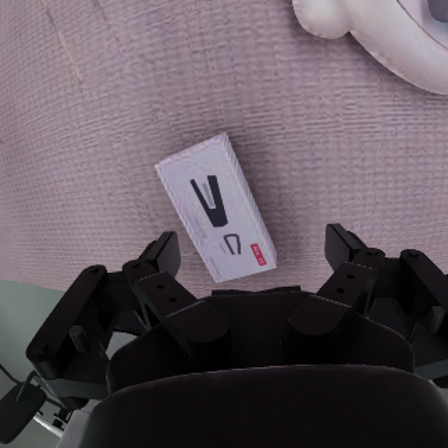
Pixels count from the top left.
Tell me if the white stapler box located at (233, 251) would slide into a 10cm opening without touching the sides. Yes.
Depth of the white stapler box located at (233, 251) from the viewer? About 23.2cm.
